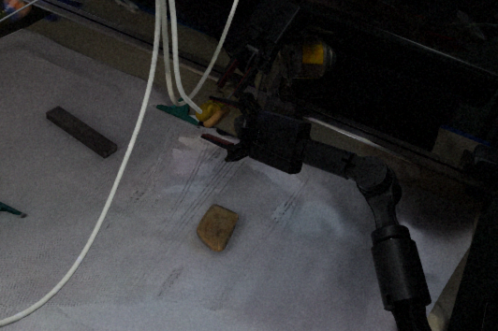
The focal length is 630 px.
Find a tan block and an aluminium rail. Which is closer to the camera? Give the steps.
Tan block: at (212, 237), depth ≈ 146.3 cm
Aluminium rail: at (433, 163), depth ≈ 179.7 cm
Depths: 146.3 < 179.7
Answer: tan block
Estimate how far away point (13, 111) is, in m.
1.768
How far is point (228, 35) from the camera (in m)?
2.211
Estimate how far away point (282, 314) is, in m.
1.337
